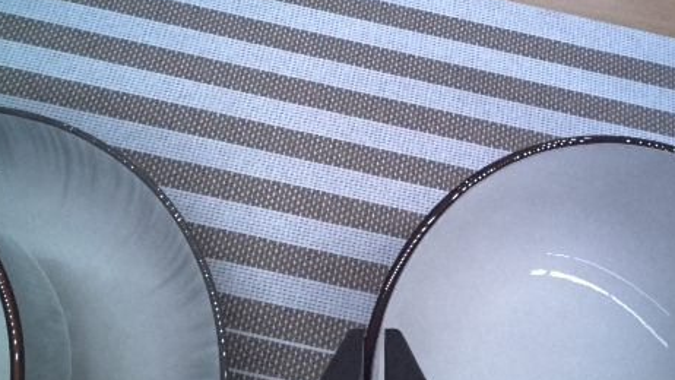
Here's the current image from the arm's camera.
Which lies at the greater depth: the spot at pixel (139,29) or the spot at pixel (652,294)? -> The spot at pixel (139,29)
Estimate depth: the spot at pixel (152,70). Round it. -> About 8 inches
How far is the spot at pixel (441,203) from where the picture was taken? Round it. -> About 4 inches
How far from the camera would you say the spot at pixel (341,205) is? Round it. -> About 8 inches
Please report the distance between the lens and the spot at pixel (120,65). Round it. -> About 8 inches
If I'm looking through this camera, how far away is the spot at pixel (383,160)? Round it. -> About 8 inches
